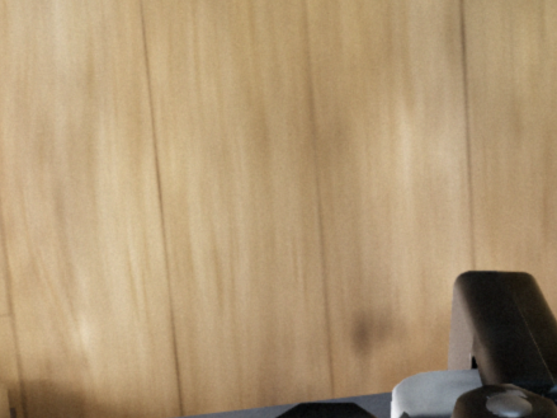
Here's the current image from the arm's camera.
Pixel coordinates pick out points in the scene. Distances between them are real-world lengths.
Between the spot at pixel (472, 164) and the spot at pixel (32, 207), the distance is 38.6 cm.
The camera is separated from the spot at pixel (391, 313) by 101.8 cm.
In the real scene, the spot at pixel (553, 253) and the spot at pixel (414, 217) are separated by 13.5 cm, point to point.
The spot at pixel (553, 253) is at a depth of 102.3 cm.
